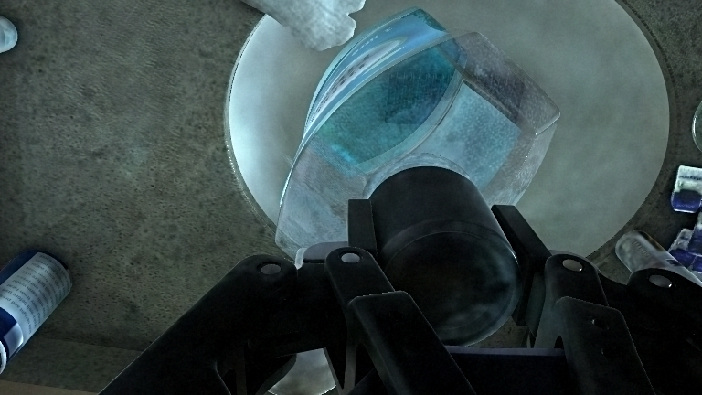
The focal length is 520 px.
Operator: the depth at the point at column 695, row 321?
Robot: 11.0 centimetres
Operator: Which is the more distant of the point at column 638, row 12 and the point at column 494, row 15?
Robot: The point at column 494, row 15
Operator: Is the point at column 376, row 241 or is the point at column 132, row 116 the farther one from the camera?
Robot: The point at column 132, row 116
